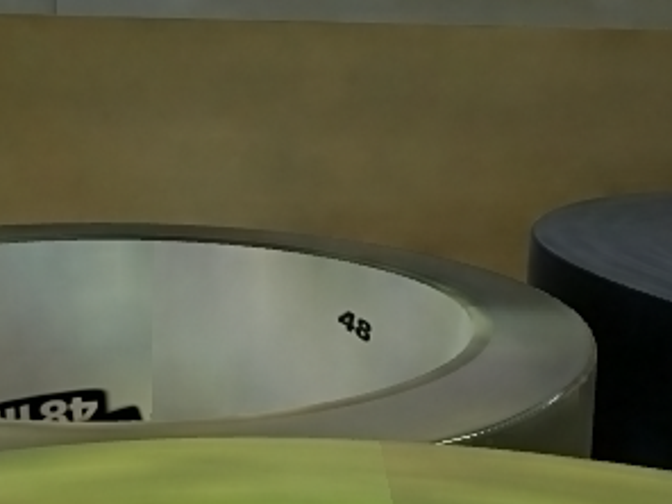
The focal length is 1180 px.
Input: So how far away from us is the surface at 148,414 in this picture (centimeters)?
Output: Approx. 16.5 cm.
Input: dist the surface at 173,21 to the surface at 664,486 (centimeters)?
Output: Approx. 20.5 cm.
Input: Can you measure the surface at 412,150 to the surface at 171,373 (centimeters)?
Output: Approx. 11.8 cm.
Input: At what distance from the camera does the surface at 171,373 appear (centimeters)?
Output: Approx. 16.4 cm.
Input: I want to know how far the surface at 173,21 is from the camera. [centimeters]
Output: Approx. 26.0 cm.
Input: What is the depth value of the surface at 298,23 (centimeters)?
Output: Approx. 26.1 cm.
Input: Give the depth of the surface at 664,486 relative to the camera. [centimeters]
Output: Approx. 7.4 cm.
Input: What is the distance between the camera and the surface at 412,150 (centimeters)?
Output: Approx. 26.7 cm.
